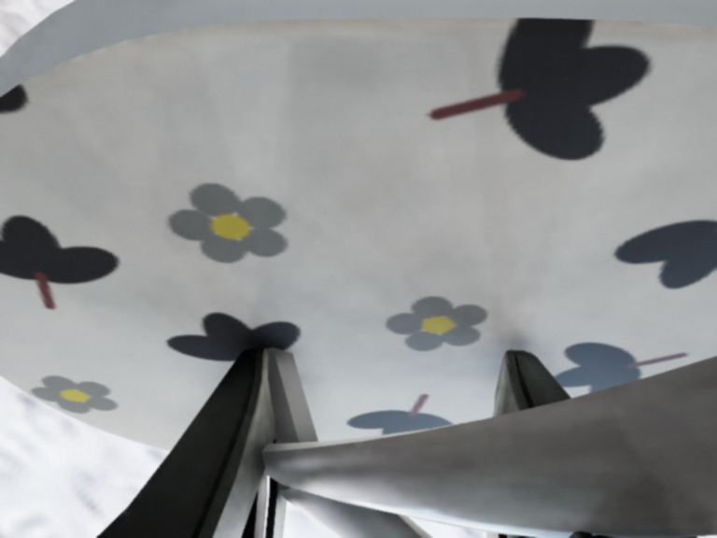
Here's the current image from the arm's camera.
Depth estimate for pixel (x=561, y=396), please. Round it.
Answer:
Looks like 9 centimetres.
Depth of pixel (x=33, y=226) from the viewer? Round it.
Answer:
Approximately 8 centimetres.
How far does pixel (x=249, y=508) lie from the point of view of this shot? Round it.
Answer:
8 centimetres or so.
